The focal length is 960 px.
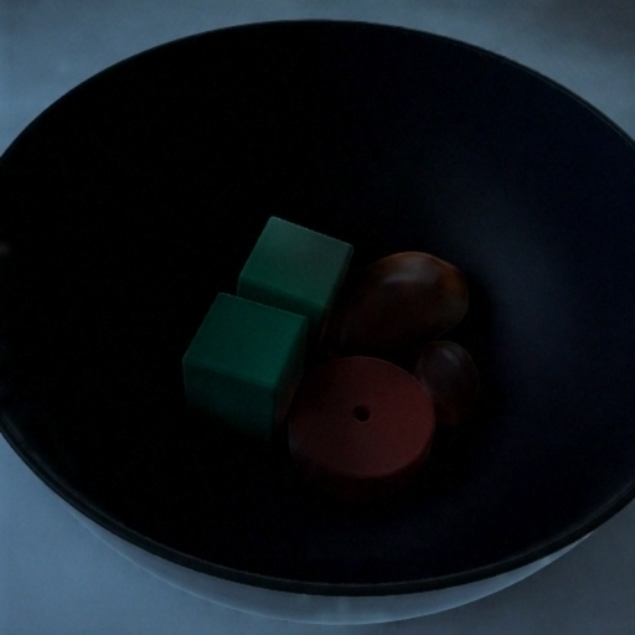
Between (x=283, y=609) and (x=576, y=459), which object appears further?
(x=576, y=459)

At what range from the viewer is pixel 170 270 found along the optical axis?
28.3cm

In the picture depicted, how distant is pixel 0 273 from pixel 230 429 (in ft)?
0.235

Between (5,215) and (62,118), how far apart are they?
3.1 centimetres

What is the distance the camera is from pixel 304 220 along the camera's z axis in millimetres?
297

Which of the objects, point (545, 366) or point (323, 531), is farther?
point (545, 366)

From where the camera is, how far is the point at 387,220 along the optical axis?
11.66 inches

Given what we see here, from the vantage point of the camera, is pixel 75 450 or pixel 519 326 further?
pixel 519 326

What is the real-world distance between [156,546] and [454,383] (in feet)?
0.364

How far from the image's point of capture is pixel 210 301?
0.285 meters

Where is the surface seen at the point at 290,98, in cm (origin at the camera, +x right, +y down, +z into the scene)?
(-0.8, -6.5, 28.3)

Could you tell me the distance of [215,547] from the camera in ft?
0.759

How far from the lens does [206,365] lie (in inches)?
9.42

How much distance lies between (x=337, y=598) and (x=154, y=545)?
34mm

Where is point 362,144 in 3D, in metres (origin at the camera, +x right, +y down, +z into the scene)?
(0.014, -0.053, 0.291)

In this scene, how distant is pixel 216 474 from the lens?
0.250 m

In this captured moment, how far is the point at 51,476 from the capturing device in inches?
6.95

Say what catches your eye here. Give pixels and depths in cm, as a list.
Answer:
- red cylinder [335,439]: 24.3 cm
- green block [222,357]: 24.1 cm
